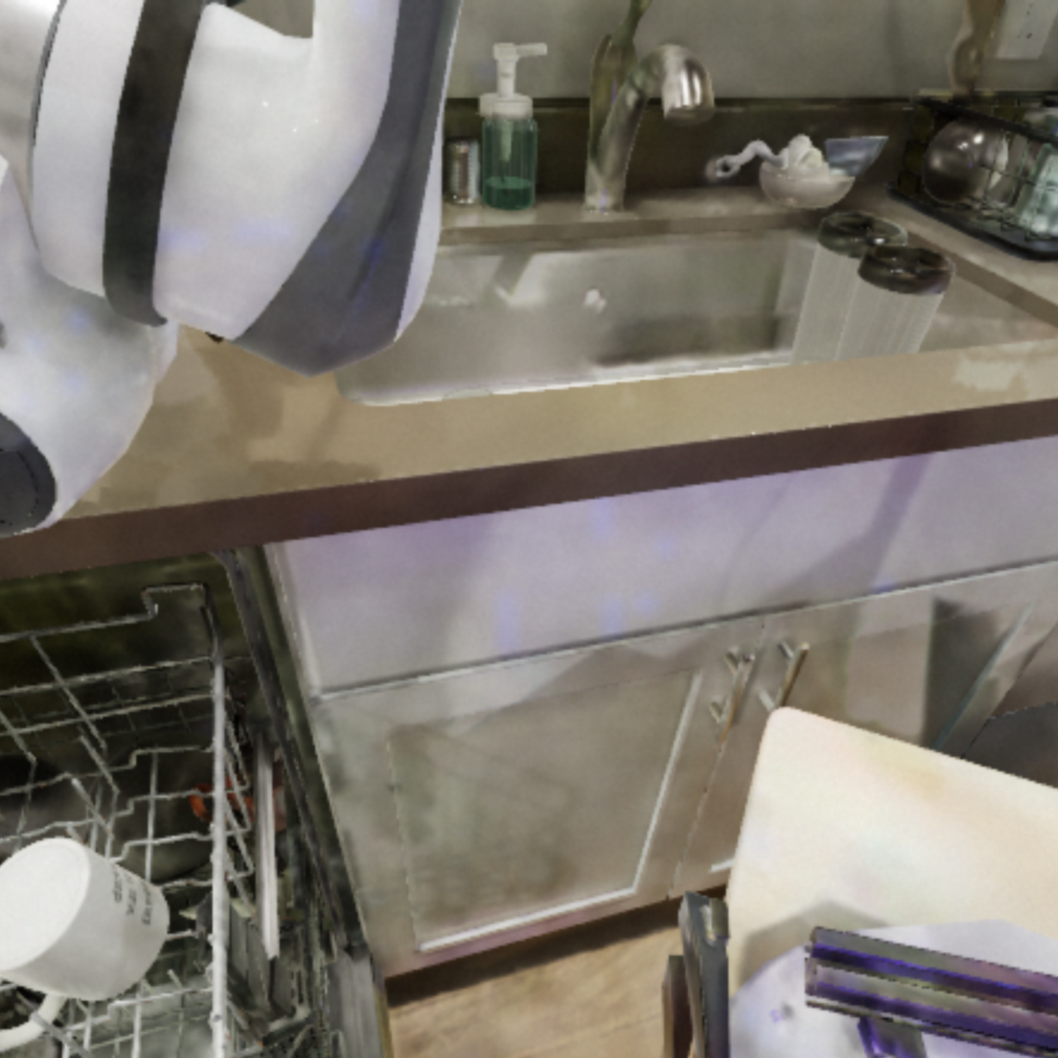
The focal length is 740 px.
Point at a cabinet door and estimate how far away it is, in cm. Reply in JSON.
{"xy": [500, 858], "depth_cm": 88.1}
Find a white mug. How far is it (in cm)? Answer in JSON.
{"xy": [58, 896], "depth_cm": 48.3}
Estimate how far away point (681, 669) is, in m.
0.717
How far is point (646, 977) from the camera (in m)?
1.118
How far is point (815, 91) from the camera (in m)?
1.012
